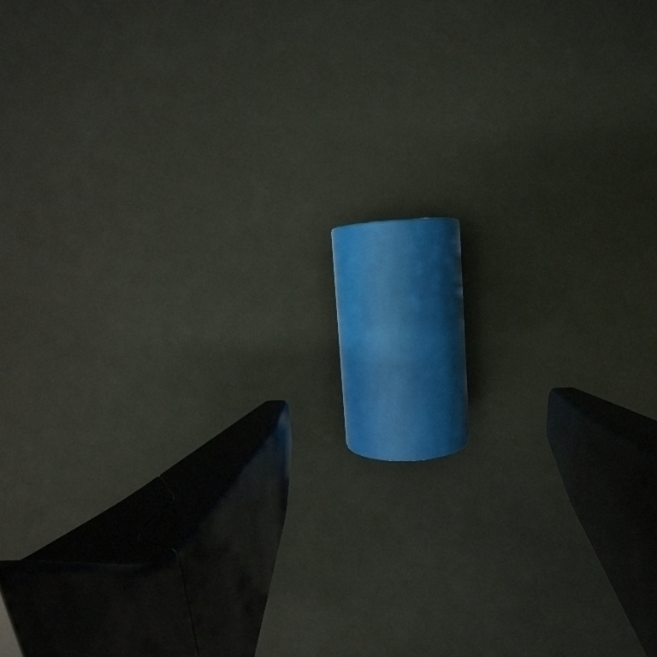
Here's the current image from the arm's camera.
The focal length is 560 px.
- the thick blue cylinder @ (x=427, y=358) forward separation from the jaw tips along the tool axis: 26 millimetres
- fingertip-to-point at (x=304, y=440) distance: 67 millimetres
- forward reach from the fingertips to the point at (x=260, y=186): 69 millimetres
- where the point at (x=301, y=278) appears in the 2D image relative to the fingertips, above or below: above
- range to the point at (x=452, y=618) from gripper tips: 99 millimetres
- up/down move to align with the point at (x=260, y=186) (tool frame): 37 millimetres up
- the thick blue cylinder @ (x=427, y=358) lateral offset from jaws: 5 millimetres to the right
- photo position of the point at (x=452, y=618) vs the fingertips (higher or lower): lower
